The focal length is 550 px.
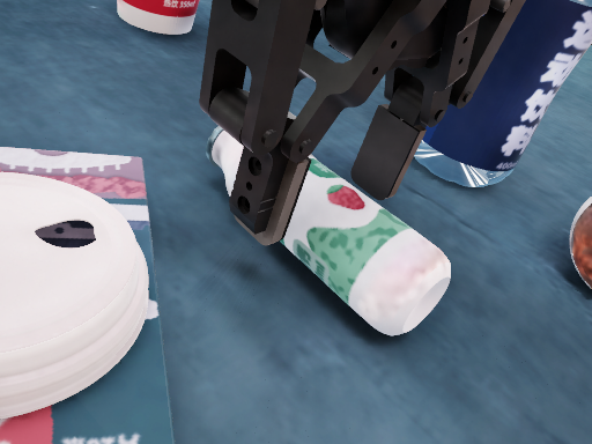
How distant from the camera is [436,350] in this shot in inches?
8.38

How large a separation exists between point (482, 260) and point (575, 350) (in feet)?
0.190

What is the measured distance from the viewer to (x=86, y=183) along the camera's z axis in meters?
0.205

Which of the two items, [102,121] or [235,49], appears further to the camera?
[102,121]

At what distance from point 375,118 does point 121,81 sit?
6.24 inches

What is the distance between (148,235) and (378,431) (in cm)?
10.0

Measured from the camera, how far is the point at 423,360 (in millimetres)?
207

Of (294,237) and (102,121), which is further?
(102,121)

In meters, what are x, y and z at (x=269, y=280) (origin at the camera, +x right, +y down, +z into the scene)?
(-0.010, 0.023, 0.218)

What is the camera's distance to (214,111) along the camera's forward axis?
0.158 metres

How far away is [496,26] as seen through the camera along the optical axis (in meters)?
0.214

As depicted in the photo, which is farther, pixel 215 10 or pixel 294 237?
pixel 294 237

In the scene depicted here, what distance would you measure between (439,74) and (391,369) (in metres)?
0.108

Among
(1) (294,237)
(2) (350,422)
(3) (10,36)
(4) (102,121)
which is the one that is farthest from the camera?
(3) (10,36)

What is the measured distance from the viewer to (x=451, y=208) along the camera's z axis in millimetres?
306

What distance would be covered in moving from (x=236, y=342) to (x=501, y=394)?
100 millimetres

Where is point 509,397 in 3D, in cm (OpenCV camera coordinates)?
(7.9, 6.5, 20.4)

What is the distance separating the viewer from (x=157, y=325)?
0.162 metres

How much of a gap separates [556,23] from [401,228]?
0.470ft

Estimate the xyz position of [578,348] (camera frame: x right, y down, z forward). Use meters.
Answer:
(0.122, 0.055, 0.239)

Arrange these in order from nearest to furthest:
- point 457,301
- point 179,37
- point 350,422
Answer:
point 350,422 → point 457,301 → point 179,37

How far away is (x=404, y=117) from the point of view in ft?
0.751

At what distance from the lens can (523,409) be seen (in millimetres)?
201
